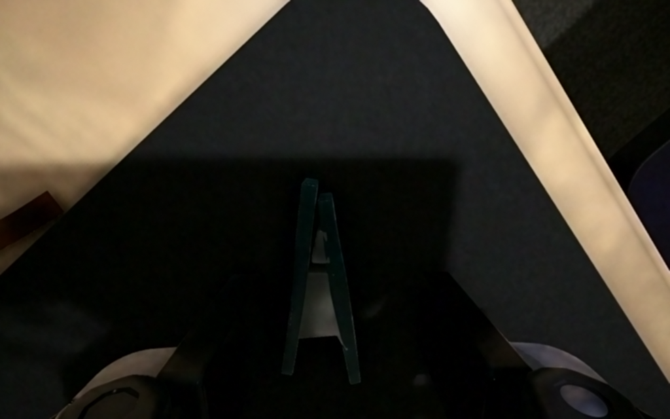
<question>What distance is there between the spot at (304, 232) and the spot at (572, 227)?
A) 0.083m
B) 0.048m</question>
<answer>A) 0.083m</answer>
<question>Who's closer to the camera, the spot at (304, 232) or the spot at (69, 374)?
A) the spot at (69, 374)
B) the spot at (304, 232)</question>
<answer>B) the spot at (304, 232)</answer>
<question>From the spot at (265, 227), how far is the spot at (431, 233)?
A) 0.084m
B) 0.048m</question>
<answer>B) 0.048m</answer>
